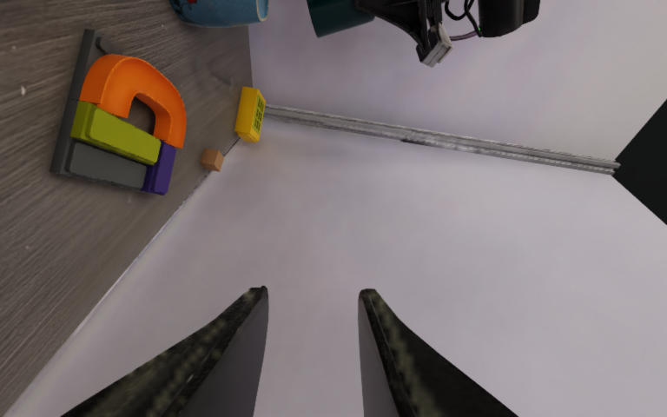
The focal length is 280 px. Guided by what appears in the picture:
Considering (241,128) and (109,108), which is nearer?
(109,108)

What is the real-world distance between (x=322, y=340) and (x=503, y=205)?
0.471 meters

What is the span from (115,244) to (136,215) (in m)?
0.042

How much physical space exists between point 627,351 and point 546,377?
138mm

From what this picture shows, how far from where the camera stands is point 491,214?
56.3 centimetres

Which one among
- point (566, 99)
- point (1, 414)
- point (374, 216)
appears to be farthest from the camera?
point (566, 99)

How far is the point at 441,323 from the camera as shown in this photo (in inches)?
14.71

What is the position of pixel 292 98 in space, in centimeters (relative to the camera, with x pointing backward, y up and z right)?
(-75.3, 29.0, -10.9)

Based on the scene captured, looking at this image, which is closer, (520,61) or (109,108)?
(109,108)

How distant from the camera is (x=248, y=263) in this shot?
41.3 cm

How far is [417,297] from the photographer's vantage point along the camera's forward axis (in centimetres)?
40.0

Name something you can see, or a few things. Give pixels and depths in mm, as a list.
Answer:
- yellow toy brick (244, 119): 594 mm
- orange curved toy (102, 86): 243 mm
- purple rectangular block (155, 175): 336 mm
- small brown wooden block (210, 160): 475 mm
- green rectangular block (115, 130): 267 mm

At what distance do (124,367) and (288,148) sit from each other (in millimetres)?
498

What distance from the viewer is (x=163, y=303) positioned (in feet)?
1.162

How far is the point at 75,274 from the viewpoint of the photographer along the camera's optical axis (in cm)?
27.7

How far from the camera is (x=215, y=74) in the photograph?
1.577ft

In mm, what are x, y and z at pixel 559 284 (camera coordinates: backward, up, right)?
(-445, -119, 354)

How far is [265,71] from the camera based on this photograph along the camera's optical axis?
718 millimetres
